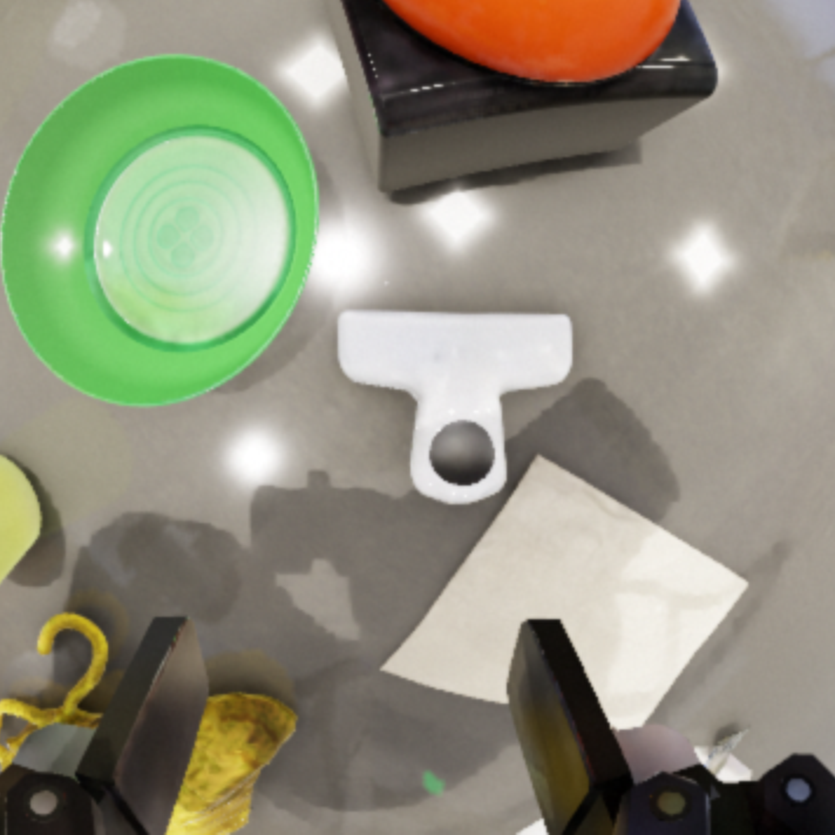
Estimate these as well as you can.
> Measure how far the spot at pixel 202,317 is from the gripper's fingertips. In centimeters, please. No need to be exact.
15 cm
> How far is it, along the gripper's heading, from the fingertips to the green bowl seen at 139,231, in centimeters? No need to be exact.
13 cm
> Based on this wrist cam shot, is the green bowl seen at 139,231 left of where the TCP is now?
Yep
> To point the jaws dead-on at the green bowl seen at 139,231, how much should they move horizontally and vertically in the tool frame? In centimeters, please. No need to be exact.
9 cm to the left, 9 cm up
